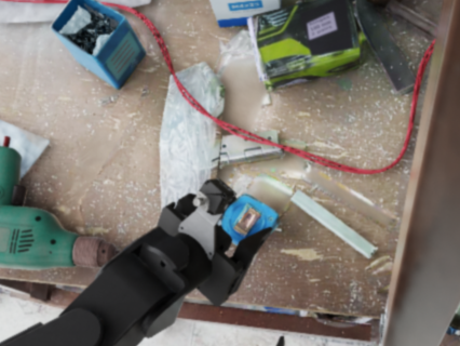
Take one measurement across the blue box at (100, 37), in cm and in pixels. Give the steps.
Actual size ≈ 11.5 cm
Edge pixels: (61, 10), (138, 65)
Apparent size = √((138 − 61)² + (65 − 10)²) = 95 px
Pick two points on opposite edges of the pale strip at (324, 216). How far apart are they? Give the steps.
Actual size ≈ 11.1 cm
Edge pixels: (294, 194), (373, 253)
Apparent size = √((373 − 294)² + (253 − 194)²) = 99 px
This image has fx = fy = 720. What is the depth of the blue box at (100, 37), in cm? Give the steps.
Distance from the camera = focal length × actual size / apparent size = 720 × 11.5 / 95 = 87.2 cm
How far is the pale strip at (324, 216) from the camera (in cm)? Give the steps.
Distance from the camera = focal length × actual size / apparent size = 720 × 11.1 / 99 = 80.7 cm
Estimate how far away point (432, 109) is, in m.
0.319
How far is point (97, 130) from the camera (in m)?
0.898
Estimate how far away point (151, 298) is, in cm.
64.8
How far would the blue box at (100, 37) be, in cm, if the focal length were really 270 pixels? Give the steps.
Distance from the camera = focal length × actual size / apparent size = 270 × 11.5 / 95 = 32.7 cm
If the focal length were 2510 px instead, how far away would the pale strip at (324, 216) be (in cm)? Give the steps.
Distance from the camera = focal length × actual size / apparent size = 2510 × 11.1 / 99 = 281.4 cm
